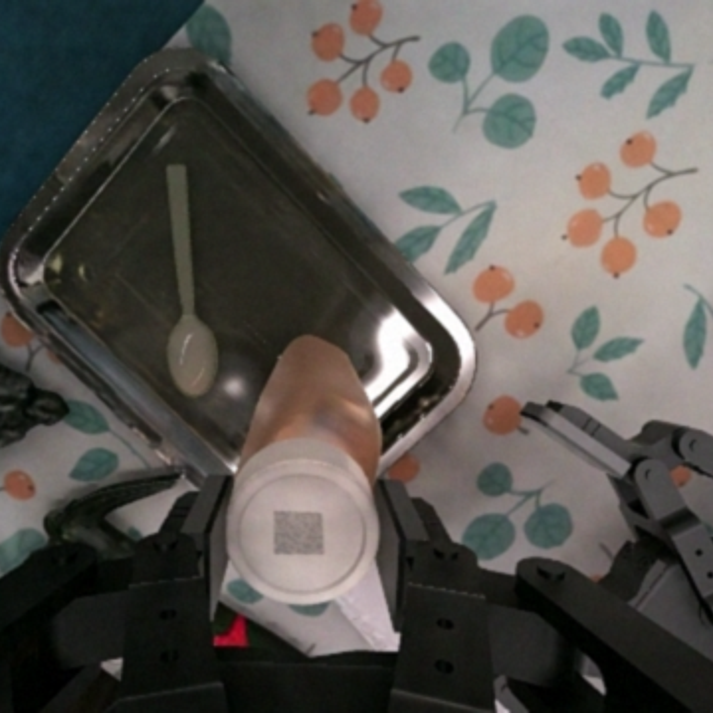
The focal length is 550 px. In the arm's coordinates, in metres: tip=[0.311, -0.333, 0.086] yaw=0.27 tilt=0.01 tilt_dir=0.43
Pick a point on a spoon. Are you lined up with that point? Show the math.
Spoon: at (201, 357)
Spot straight below the gripper: (302, 390)
Gap right in the picture ~ -0.063 m
Gap up in the picture ~ 0.011 m
Picture right, in the arm's axes = (cos(yaw), sin(yaw)) = (cos(0.27), sin(0.27)) = (0.964, 0.267)
Picture up, in the arm's axes = (-sin(yaw), cos(yaw)) = (-0.267, 0.964)
Move = gap right * picture right + gap up * picture up = -0.063 * (0.964, 0.267) + 0.011 * (-0.267, 0.964) = (-0.064, -0.006) m
New position = tip + move = (0.311, -0.333) + (-0.064, -0.006) = (0.247, -0.339) m
Length of the move = sqrt((-0.064)**2 + (-0.006)**2) = 0.064 m
Lined up (within 0.02 m)? 0.064 >= 0.02, so no
